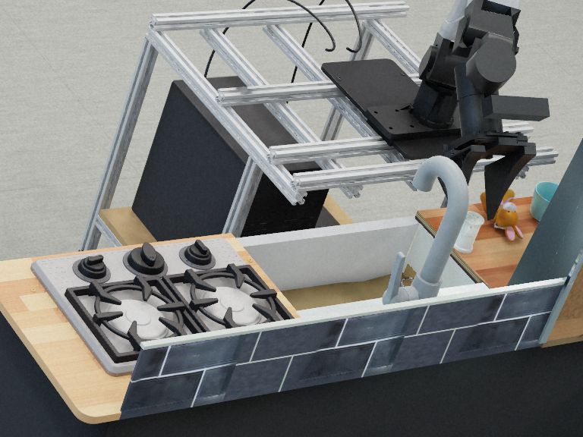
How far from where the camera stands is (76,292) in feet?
9.013

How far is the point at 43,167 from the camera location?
3954 millimetres

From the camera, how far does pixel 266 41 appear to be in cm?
456.7

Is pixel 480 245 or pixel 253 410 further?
pixel 480 245

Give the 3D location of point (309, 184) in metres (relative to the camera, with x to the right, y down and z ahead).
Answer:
(0.025, -0.047, 3.178)

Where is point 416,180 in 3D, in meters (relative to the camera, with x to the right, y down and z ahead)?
(0.159, -0.048, 2.900)

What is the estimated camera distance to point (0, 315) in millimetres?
2816

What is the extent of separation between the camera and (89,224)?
3622mm

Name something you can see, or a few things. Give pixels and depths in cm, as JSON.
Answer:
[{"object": "tap spout", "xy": [427, 178], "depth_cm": 289.0}, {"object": "knob", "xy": [142, 262], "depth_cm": 283.0}, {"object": "tap lever", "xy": [398, 294], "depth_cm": 288.4}]

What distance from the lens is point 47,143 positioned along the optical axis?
4.019m

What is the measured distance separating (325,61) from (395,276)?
1759 mm

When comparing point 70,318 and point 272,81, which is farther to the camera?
point 272,81

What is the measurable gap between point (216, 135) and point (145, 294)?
67.3cm

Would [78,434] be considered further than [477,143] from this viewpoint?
No

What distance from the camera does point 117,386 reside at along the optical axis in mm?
2652

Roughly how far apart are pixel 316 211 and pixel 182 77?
298 mm

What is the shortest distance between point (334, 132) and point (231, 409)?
1.123 metres

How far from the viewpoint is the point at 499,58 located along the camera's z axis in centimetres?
301.8
